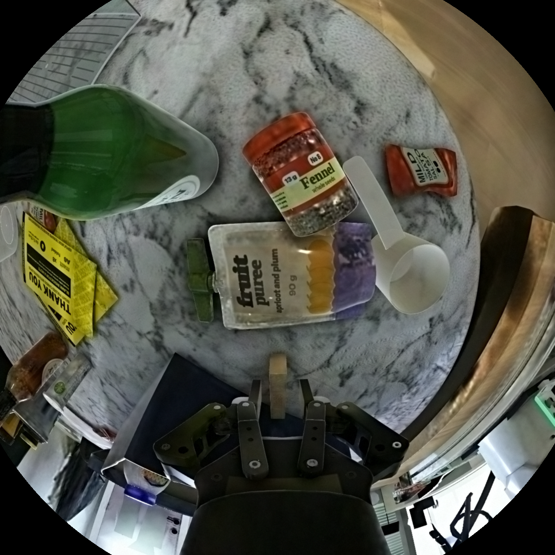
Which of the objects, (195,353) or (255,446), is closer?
(255,446)

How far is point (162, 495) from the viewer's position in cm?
21.6

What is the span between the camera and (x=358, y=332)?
18.6 centimetres

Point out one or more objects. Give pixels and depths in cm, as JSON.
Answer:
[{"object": "yellow printed packet", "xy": [48, 268], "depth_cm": 15.4}, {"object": "wooden block", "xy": [279, 360], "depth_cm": 18.5}, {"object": "white plastic scoop", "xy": [423, 266], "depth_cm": 14.3}, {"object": "red lidded jar", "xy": [300, 172], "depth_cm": 9.6}, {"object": "green bottle", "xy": [135, 162], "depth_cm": 4.9}, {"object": "fruit puree pouch", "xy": [297, 287], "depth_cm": 14.0}]

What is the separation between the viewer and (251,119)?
12.0 cm

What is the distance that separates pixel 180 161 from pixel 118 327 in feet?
0.642

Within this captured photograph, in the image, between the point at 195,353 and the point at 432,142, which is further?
the point at 195,353

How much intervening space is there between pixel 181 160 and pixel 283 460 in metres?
0.143

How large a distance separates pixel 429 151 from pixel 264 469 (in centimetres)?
21.6

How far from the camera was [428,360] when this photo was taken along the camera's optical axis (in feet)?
0.678

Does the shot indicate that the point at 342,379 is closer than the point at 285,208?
No

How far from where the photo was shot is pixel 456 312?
181 millimetres

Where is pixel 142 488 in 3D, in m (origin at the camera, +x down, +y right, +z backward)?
(0.244, -0.157, -0.140)

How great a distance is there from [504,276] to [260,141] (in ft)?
0.969

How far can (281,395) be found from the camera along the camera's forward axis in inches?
7.21

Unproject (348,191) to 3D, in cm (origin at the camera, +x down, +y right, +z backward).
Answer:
(-4.4, 3.6, -10.4)

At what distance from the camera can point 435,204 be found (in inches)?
5.49

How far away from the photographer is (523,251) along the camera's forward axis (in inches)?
5.34
